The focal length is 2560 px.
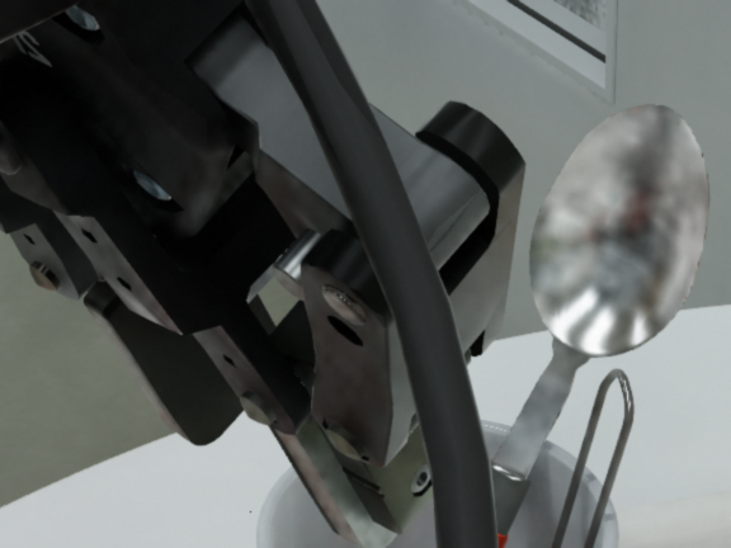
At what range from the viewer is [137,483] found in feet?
2.450

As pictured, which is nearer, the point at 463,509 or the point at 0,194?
the point at 463,509

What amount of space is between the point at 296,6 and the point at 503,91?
65.02 inches

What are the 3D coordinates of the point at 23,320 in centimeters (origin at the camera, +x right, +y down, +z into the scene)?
(-27.9, 3.8, 208.2)

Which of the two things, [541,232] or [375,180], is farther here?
[541,232]

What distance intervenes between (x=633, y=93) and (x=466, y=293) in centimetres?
144.7

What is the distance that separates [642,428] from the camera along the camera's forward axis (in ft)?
2.499

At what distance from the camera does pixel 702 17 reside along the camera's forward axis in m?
1.633

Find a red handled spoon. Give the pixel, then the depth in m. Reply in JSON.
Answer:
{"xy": [633, 207], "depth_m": 0.584}

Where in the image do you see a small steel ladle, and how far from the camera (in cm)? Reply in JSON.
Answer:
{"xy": [559, 542], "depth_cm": 58.8}

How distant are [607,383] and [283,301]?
152.9 centimetres

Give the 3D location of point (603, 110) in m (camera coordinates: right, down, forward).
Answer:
(0.164, -0.112, 1.765)

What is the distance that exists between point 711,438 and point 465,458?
543 millimetres

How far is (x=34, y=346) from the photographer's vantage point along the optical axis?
6.729 ft

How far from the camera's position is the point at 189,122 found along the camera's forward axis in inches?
10.90

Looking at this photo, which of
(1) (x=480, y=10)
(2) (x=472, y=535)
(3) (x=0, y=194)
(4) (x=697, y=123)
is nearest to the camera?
(2) (x=472, y=535)

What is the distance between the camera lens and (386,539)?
1.219ft

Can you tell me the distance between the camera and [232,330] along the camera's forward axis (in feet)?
1.053

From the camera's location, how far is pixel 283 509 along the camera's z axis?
58.5cm
